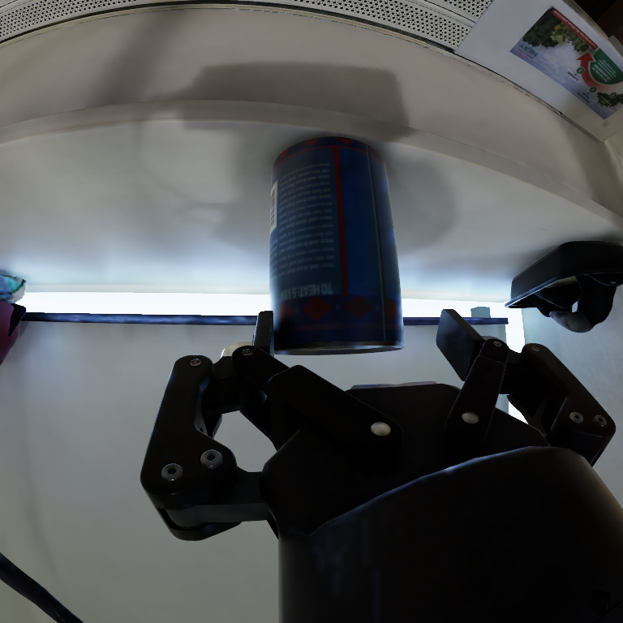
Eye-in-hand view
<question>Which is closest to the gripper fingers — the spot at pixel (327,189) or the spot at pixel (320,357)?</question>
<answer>spot at pixel (327,189)</answer>
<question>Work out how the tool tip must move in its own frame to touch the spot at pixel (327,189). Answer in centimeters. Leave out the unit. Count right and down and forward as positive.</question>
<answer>(-1.5, -6.6, 0.7)</answer>
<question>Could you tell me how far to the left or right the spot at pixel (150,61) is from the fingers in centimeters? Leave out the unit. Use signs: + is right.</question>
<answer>-13.5</answer>
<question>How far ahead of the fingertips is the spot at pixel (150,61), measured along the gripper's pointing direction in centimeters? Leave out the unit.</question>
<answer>7.0</answer>
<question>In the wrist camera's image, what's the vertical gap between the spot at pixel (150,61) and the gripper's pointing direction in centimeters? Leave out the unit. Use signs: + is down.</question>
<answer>-17.0</answer>
